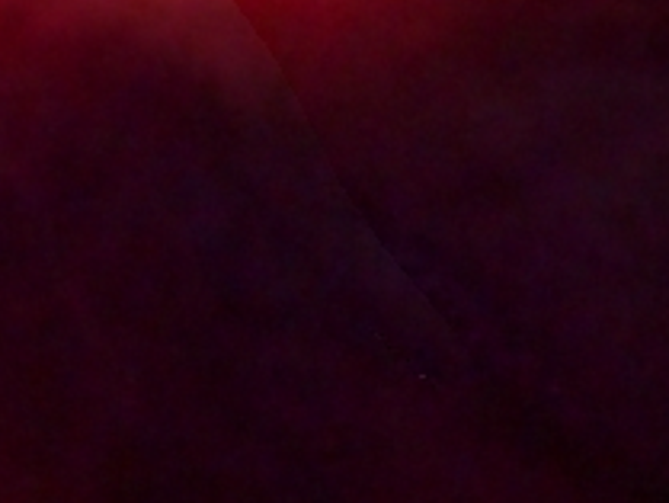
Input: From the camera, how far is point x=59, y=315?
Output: Looks like 95 mm.
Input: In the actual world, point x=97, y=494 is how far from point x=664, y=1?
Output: Close to 56 mm.
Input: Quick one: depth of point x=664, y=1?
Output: It's roughly 127 mm from the lens.
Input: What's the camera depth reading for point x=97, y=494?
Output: Roughly 90 mm from the viewpoint.
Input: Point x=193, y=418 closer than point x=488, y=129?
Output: Yes
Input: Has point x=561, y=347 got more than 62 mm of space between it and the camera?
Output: Yes
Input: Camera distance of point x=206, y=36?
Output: It's about 110 mm away.
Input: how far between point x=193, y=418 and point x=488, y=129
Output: I get 33 mm.
